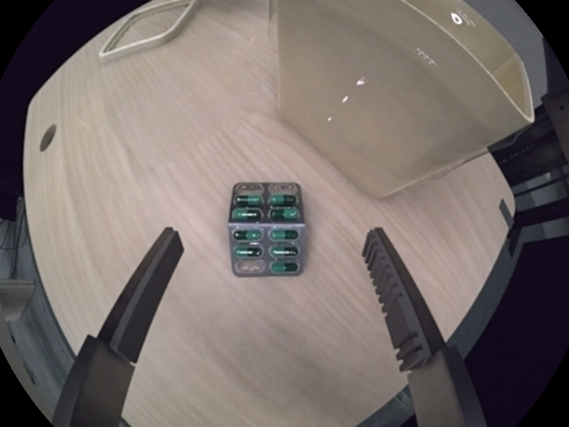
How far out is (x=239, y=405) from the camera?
139 mm

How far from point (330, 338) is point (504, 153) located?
0.632 m

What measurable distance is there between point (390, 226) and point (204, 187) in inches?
6.60

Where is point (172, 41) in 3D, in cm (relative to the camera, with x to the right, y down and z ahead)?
(-16.5, -25.4, 21.7)

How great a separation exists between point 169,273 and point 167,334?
12.6 centimetres

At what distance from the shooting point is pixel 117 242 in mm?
161

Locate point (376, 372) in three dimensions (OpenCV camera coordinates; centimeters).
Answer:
(8.6, 14.8, 15.0)

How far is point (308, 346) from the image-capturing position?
154mm

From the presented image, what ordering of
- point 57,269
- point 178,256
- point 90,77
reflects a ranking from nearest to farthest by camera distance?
1. point 178,256
2. point 57,269
3. point 90,77

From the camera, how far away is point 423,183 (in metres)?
0.189

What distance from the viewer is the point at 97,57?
0.213 metres

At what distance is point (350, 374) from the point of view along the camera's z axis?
0.491 ft

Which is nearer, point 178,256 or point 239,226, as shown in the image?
point 178,256

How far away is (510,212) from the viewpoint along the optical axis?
0.194m

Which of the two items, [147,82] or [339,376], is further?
[147,82]

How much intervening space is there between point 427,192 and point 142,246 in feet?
0.915

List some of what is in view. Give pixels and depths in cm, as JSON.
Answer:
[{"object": "cream square bin", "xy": [373, 59], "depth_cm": 6.9}]

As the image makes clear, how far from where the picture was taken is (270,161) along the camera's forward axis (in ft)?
0.602
